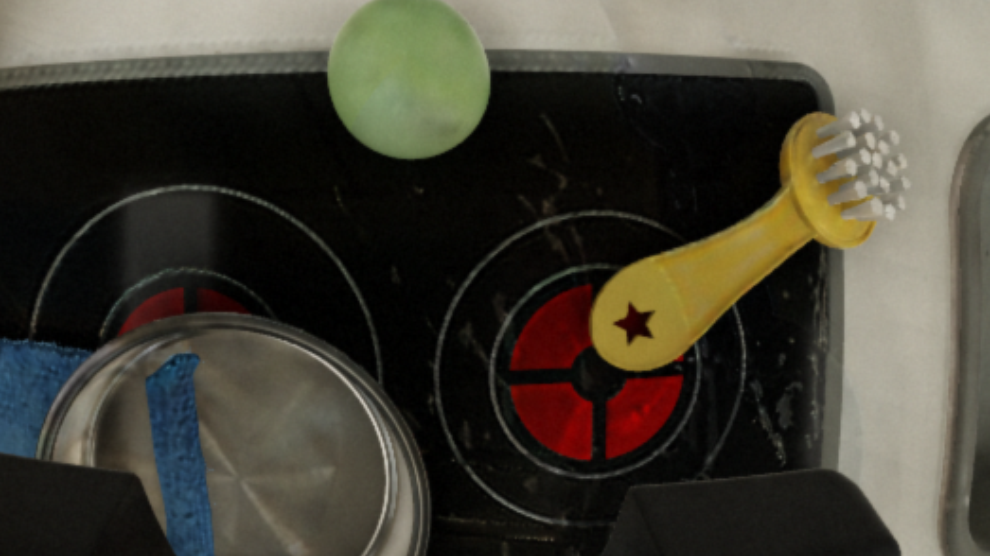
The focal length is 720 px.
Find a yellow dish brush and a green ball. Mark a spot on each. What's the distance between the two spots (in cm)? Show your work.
Yellow dish brush: at (712, 269), depth ≈ 19.1 cm
Green ball: at (415, 76), depth ≈ 15.7 cm
Gap across the image ≈ 9.2 cm
Depth gap = 19.1 − 15.7 = 3.4 cm
Straight-line distance = √(gap across the image² + depth gap²) = √(9.2² + 3.4²) = 9.8 cm
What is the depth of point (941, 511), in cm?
20.2
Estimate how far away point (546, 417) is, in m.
0.19
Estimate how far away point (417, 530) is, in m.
0.16
